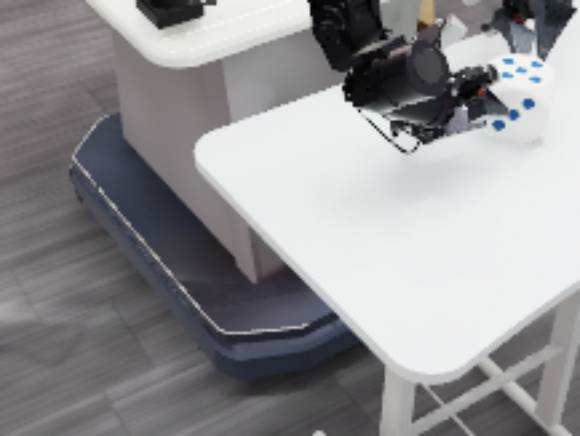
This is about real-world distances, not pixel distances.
How distant is point x=177, y=215 from point x=418, y=349? Roughly is fine.

1.0 metres

Which is closer to the camera if you compare point x=418, y=349 and point x=271, y=36?

point x=418, y=349

Point x=30, y=303 — depth? Roughly is fine.

2.0 metres

Work out how far point x=60, y=341 is from the camera's viewpoint. Roughly is fine.

1.9 metres

Point x=100, y=38 from point x=308, y=322, distance? Roughly is fine.

1.3 metres

Estimate the real-world distance between point x=60, y=341 and point x=271, y=36. Roughly is fine.

0.8 metres

Would you say point x=308, y=322 sits under 4 metres away from the camera? Yes or no?

yes

the depth at point x=100, y=38? Roughly is fine.

2.8 metres

